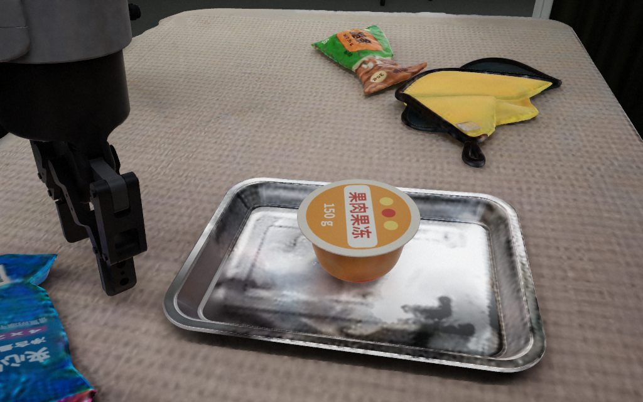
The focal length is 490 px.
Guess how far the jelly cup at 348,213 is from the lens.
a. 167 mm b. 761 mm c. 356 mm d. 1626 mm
c.
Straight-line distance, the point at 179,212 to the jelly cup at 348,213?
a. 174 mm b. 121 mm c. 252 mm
a.
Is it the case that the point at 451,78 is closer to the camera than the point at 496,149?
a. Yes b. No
b.
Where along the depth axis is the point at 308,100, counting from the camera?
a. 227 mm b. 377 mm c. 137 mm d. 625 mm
d.
